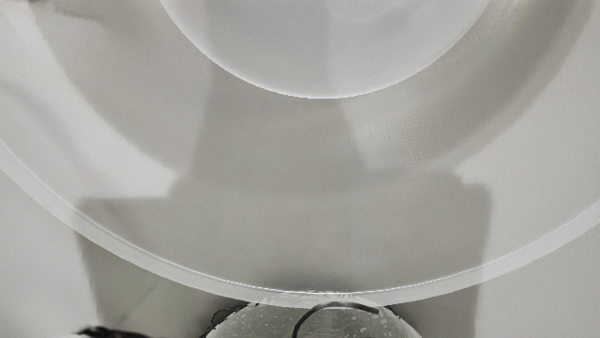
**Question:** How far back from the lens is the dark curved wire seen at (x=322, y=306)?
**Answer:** About 9.5 centimetres

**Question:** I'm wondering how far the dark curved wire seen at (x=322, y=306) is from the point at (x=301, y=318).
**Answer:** About 0.5 centimetres

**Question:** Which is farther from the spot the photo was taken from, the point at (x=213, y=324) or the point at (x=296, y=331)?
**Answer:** The point at (x=213, y=324)

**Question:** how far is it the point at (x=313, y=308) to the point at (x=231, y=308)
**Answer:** About 6.6 centimetres

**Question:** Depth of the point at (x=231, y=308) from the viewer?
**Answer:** About 15.7 centimetres

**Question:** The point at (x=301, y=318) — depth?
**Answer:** About 9.7 centimetres

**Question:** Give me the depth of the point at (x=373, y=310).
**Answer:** About 9.5 centimetres

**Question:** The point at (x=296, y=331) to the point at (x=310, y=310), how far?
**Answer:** About 0.5 centimetres

